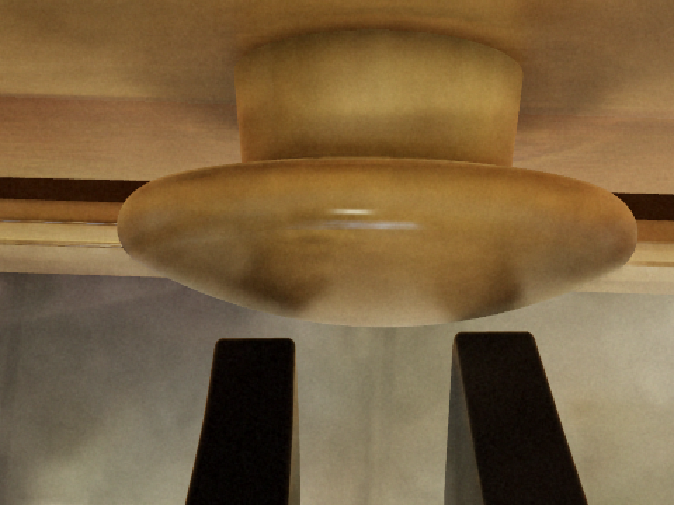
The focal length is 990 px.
> Tell which is farther away: the spot at (x=107, y=247) or the spot at (x=669, y=124).
the spot at (x=107, y=247)
> Please report the distance between the lens and the spot at (x=551, y=44). (in mm)
approx. 83 mm
> Guess how far the spot at (x=10, y=401) is from the lens. (in mm)
approx. 764 mm
> Which one is closer to the lens, the spot at (x=402, y=456) or the spot at (x=209, y=199), in this image?
the spot at (x=209, y=199)
